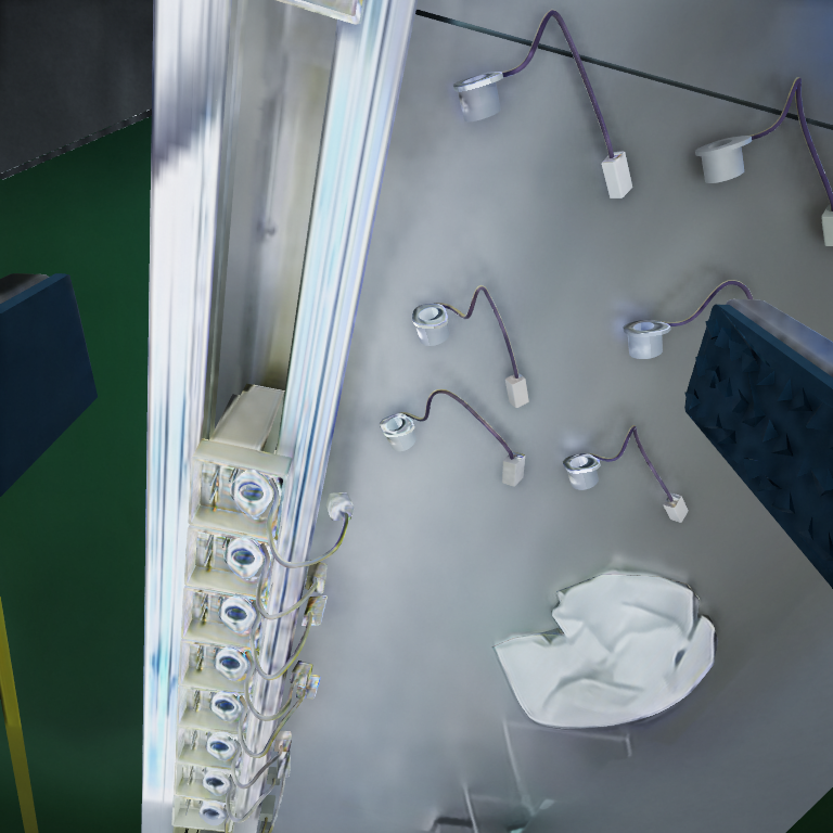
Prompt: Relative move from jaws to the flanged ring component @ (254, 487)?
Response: Should be 88 millimetres to the left, 173 millimetres down and 208 millimetres forward.

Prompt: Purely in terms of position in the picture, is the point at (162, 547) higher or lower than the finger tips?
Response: The point at (162, 547) is lower in the picture.

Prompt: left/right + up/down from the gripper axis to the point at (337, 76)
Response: Aligning the claw with the point at (337, 76) in the tool frame takes 27 millimetres to the left and 38 millimetres up.

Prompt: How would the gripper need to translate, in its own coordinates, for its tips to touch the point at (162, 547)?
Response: Should be 156 millimetres to the left, 226 millimetres down and 219 millimetres forward.

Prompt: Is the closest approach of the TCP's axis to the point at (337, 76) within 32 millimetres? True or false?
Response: False

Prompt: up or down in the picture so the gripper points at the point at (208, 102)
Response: The answer is up.

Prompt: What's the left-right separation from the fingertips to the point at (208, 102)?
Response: 83 millimetres to the left, roughly.

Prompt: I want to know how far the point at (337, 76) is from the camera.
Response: 262 millimetres from the camera.

